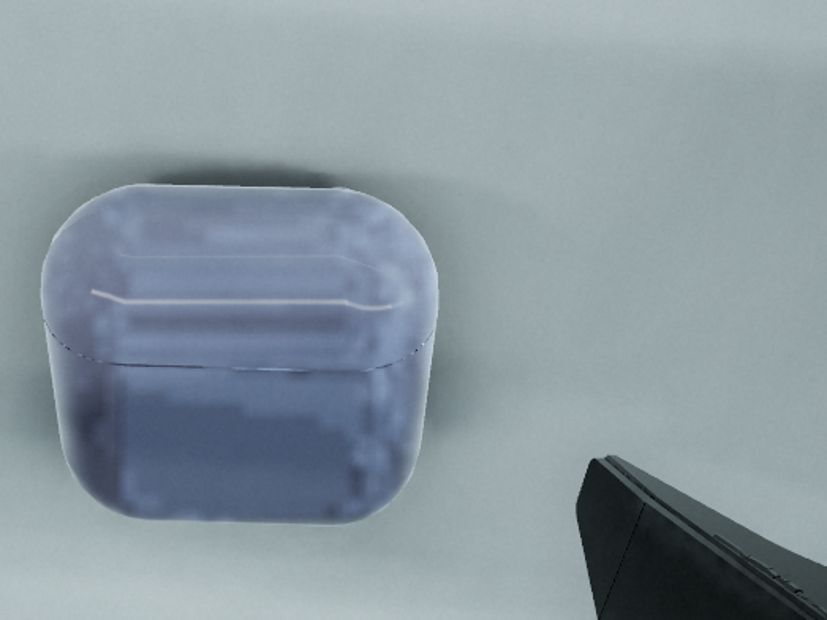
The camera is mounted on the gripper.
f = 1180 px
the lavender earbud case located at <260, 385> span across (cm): 4.3
